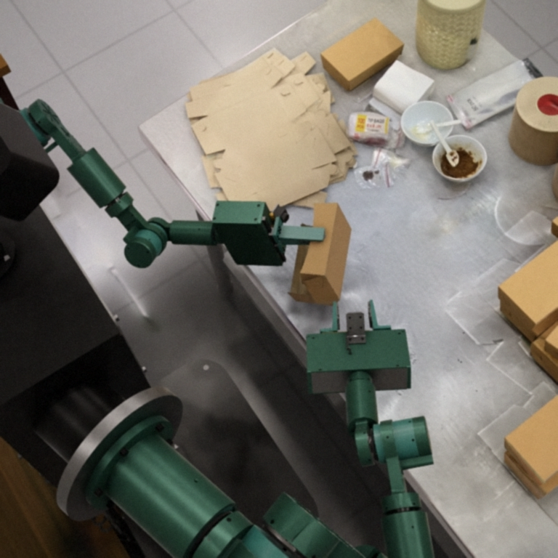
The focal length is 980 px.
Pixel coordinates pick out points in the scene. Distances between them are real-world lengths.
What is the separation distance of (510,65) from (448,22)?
0.19m

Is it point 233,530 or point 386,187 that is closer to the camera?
point 233,530

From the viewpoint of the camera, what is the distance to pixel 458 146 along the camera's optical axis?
1.89m

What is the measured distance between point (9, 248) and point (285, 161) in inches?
36.93

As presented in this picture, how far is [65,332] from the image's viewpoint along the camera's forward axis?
3.308ft

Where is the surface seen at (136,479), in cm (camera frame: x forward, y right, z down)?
(99.2, -14.4, 20.3)

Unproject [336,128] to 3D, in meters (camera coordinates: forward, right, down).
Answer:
(1.944, 0.113, -0.299)

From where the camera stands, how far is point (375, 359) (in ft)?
4.68

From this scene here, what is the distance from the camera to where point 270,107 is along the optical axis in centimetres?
197.8

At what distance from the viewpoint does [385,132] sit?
1.92 meters

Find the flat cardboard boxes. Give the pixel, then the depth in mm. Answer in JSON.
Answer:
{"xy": [246, 131], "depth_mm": 1956}

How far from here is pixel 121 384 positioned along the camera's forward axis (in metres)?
1.10

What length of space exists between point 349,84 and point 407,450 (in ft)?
2.97

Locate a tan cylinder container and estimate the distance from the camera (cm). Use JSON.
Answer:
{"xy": [521, 139], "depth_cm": 184.4}

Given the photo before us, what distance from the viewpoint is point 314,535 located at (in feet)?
3.11

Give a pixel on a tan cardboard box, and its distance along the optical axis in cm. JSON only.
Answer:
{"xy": [323, 289], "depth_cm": 166.6}

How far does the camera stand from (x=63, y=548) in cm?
191.4

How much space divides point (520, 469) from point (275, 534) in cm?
73.3

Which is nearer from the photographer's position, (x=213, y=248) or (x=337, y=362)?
(x=337, y=362)

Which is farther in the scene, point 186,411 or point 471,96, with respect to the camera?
point 186,411

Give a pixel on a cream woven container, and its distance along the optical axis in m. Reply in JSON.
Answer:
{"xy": [437, 38], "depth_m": 1.913}
